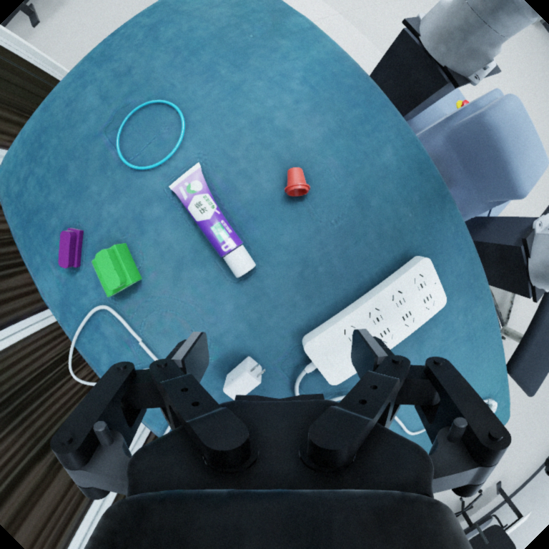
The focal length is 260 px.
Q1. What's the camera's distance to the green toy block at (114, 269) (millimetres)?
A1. ~299 millimetres

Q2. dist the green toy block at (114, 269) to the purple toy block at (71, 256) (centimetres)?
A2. ~11.6 centimetres

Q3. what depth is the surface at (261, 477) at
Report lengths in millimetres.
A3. ~47 millimetres

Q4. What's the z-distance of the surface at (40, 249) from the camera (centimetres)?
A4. ~33.9 centimetres

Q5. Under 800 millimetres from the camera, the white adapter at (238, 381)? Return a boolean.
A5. true

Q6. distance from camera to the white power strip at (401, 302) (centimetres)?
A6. ~33.7 centimetres

